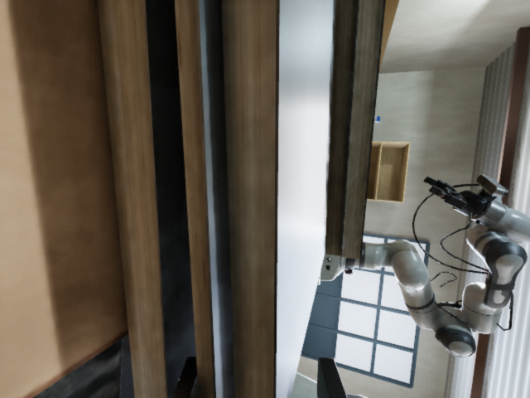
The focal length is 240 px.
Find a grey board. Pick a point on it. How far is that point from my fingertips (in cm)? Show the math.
Where the fingertips would meet: at (261, 367), depth ≈ 11.3 cm
Grey board: at (370, 21), depth ≈ 18.6 cm
Ahead = object depth - fingertip depth = 18.6 - 11.3 = 7.3 cm
Right of the fingertips ≈ 8.4 cm
Down from the fingertips ≈ -21.9 cm
Total distance = √(ahead² + right² + down²) = √(7.3² + 8.4² + (-21.9)²) = 24.6 cm
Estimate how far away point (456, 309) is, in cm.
96.3
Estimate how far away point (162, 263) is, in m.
0.09
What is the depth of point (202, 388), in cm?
10.0
